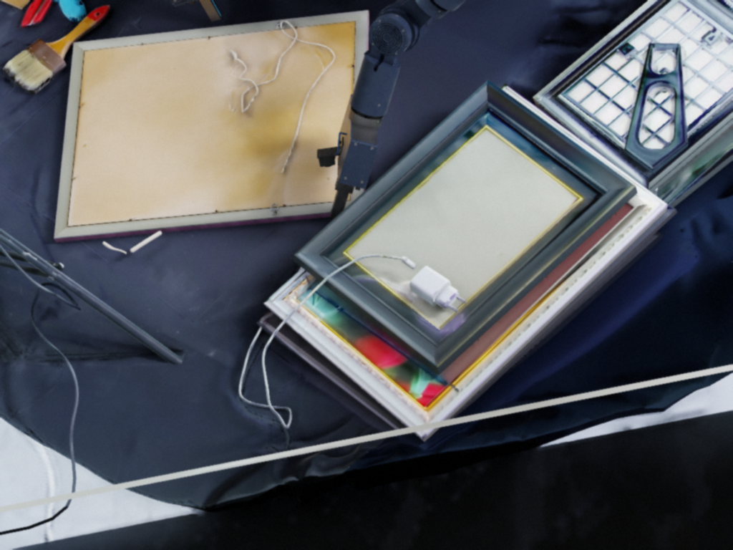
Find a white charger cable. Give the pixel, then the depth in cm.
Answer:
(404, 259), 438.3 cm

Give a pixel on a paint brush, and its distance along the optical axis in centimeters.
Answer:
(45, 62), 484.2 centimeters

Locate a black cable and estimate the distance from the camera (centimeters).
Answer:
(66, 293), 449.9 centimeters

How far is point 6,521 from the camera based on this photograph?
4.384m

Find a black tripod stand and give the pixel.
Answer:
(101, 307)

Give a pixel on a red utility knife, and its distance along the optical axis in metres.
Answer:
(38,8), 4.920 metres

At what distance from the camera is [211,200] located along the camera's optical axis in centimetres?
462.3

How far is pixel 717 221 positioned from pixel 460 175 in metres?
0.393

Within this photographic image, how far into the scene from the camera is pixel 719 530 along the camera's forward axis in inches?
163.35

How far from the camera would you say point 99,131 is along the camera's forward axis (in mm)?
4743

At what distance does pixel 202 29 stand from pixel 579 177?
2.431 ft

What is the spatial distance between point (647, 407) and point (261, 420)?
0.572 metres

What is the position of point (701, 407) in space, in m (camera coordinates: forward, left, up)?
(4.267, -0.482, -0.190)

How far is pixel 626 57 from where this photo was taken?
15.073ft

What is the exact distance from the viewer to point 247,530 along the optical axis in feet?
14.090

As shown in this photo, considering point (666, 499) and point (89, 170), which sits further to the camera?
point (89, 170)

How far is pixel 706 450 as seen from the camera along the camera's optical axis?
4225mm

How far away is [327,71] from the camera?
472.4 centimetres

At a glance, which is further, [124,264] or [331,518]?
[124,264]

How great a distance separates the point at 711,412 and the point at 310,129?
32.71 inches

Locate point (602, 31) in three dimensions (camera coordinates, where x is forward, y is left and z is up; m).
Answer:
(4.684, -0.373, 0.384)
